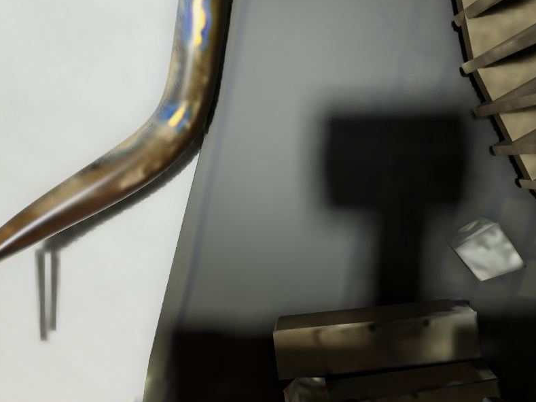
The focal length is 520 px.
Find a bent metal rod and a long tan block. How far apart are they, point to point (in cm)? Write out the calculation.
Bent metal rod: at (94, 191), depth: about 14.8 cm
Long tan block: at (320, 355), depth: about 16.8 cm
Gap in the image plane: about 8.4 cm
Depth gap = 16.8 - 14.8 = 2.0 cm
Distance = sqrt(gap in the image plane^2 + depth gap^2) = sqrt(8.4^2 + 2.0^2) = 8.6 cm
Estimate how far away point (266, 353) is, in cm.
18.6
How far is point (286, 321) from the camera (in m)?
0.176
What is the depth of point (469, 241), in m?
0.163
